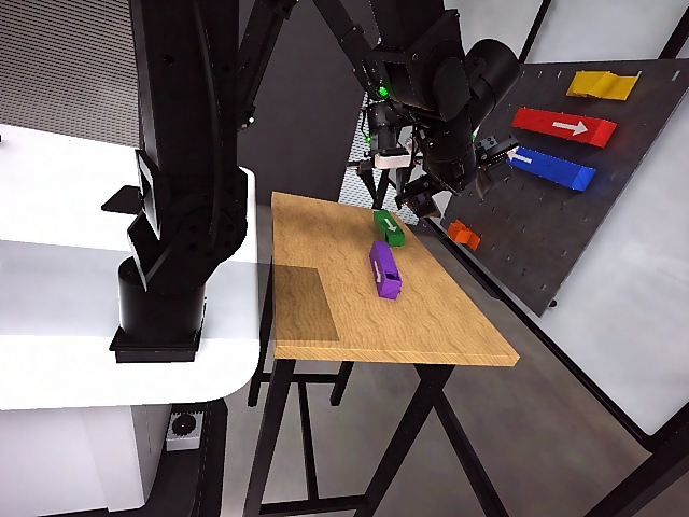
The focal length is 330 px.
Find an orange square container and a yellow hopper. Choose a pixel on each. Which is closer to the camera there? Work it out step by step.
Orange square container: at (457, 234), depth ≈ 75.2 cm
Yellow hopper: at (581, 81), depth ≈ 50.5 cm
Depths: 50.5 < 75.2
Closer to the camera: yellow hopper
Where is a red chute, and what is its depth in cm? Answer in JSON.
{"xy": [588, 126], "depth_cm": 48.5}
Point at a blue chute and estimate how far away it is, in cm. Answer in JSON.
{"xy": [549, 166], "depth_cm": 54.2}
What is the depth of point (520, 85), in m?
0.67
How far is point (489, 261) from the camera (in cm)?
69.2
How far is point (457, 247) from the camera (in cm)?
87.2
